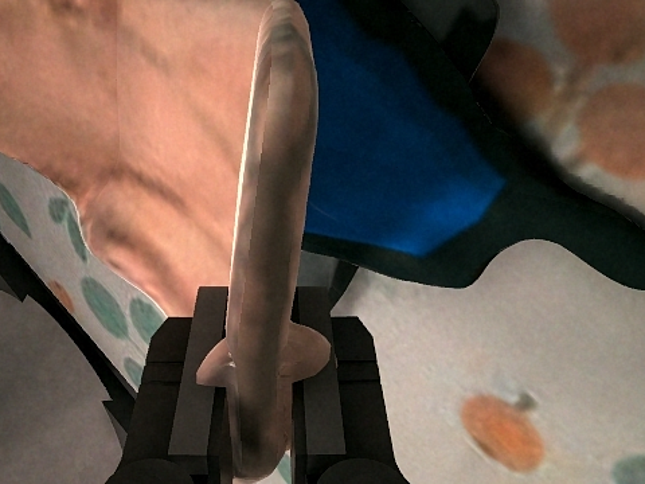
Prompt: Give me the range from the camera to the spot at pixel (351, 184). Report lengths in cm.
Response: 16.3 centimetres.

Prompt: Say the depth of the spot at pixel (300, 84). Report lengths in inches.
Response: Roughly 3.5 inches.

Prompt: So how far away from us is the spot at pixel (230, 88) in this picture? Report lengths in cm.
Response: It's about 13.6 centimetres away.

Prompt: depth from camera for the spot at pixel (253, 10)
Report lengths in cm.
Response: 12.6 centimetres or so.

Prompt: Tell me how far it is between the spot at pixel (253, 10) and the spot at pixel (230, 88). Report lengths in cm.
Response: 1.6 centimetres

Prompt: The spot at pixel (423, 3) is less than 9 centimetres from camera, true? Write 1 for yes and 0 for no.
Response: 0

